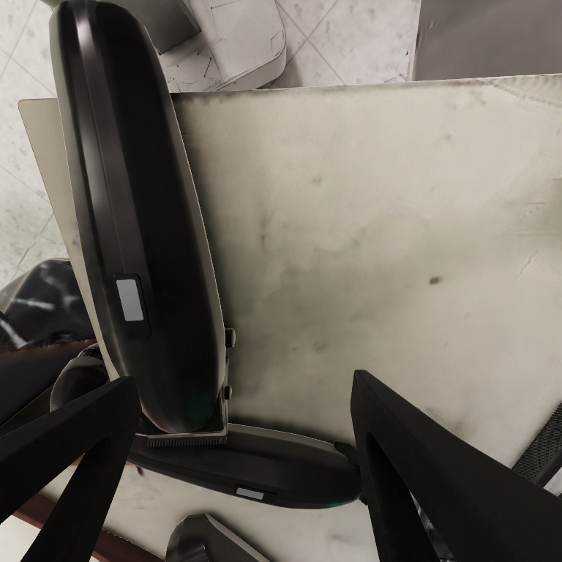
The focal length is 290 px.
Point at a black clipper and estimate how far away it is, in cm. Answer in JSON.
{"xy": [119, 136], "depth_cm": 9.2}
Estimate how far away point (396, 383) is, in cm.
17.9
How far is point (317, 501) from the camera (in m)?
0.171
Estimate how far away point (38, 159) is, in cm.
13.0
